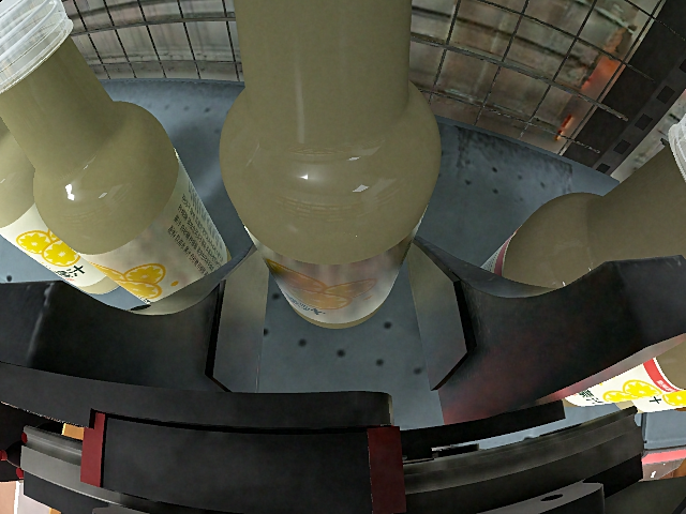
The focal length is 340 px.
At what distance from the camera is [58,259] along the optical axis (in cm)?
15.3

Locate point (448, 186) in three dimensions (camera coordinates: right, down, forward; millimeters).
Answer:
(86, -57, 265)

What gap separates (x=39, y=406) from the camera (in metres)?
0.024

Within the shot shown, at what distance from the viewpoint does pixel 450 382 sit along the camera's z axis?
0.340 feet

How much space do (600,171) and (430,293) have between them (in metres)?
0.343

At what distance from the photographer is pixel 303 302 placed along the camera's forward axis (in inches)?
5.62

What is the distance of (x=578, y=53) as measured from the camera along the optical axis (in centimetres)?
25.0

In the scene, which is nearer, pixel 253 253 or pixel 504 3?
pixel 253 253

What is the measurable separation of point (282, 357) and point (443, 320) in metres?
0.131

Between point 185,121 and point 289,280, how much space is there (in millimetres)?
254

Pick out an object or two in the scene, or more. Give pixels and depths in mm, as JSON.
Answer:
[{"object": "pale yellow juice bottle", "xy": [317, 225], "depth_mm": 77}]

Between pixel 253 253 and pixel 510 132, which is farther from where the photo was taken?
pixel 510 132

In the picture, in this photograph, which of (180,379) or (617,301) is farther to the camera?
(180,379)

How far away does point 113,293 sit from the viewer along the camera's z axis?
0.213 meters

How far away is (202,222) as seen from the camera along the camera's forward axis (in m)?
0.157

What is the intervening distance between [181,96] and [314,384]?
306 mm

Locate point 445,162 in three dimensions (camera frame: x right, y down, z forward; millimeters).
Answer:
(87, -81, 276)

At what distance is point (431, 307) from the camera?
0.114 m
